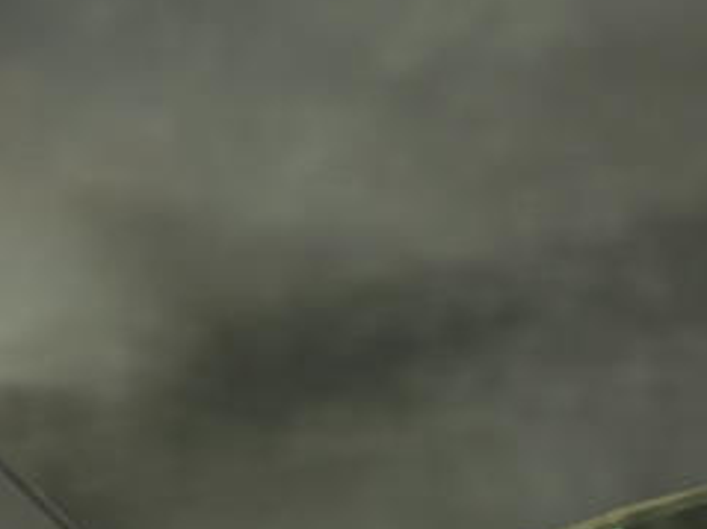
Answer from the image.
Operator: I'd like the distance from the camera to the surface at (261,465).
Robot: 28.8cm
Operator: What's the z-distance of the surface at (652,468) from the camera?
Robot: 28.0cm
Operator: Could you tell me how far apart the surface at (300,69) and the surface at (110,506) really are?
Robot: 10.5cm
